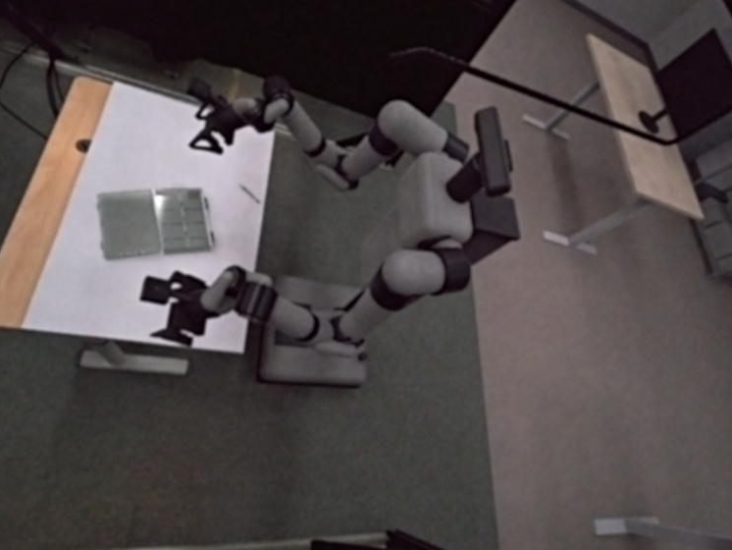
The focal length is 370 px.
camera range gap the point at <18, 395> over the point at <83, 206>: 0.30 m
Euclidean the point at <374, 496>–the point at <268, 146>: 1.55 m
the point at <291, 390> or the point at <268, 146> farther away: The point at <291, 390>
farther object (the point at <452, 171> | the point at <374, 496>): The point at <374, 496>
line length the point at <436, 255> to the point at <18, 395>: 1.58 m
